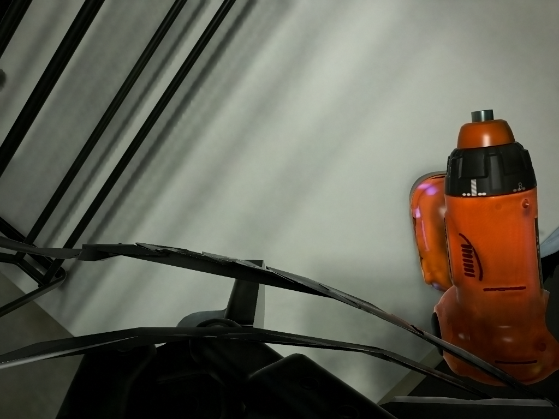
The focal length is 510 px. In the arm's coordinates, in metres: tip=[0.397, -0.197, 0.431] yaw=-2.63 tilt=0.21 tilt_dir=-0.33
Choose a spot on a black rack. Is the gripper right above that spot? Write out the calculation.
Black rack: at (60, 64)
Going straight down, the gripper lands at: (379, 167)
Gap right in the image: about -0.204 m
Gap up in the image: about 0.084 m
Image right, in the arm's axes = (cos(yaw), sin(yaw)) = (cos(-2.63), sin(-2.63)) = (-0.872, -0.490)
Image up, in the arm's axes = (-sin(yaw), cos(yaw)) = (0.490, -0.872)
Move = gap right * image right + gap up * image up = -0.204 * (-0.872, -0.490) + 0.084 * (0.490, -0.872) = (0.219, 0.027) m
New position = tip + move = (0.397, -0.197) + (0.219, 0.027) = (0.616, -0.170) m
Distance to move = sqrt(0.219^2 + 0.027^2) = 0.221 m
Lined up (within 0.02 m)? 0.221 >= 0.02, so no
